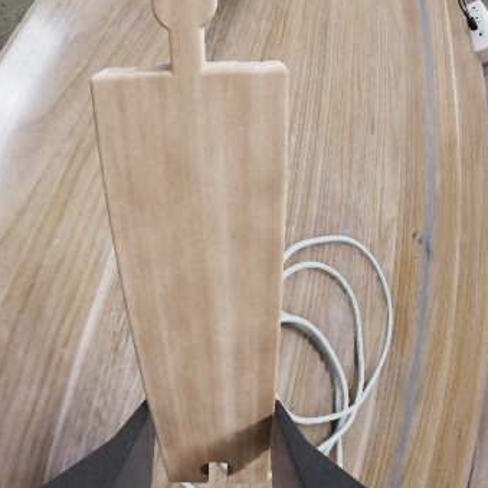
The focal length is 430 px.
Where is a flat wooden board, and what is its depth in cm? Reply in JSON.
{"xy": [180, 242], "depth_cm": 9.5}
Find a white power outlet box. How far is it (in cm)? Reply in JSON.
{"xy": [482, 51], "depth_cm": 77.5}
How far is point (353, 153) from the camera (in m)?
0.410
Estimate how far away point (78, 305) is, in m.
0.224
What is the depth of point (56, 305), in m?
0.217
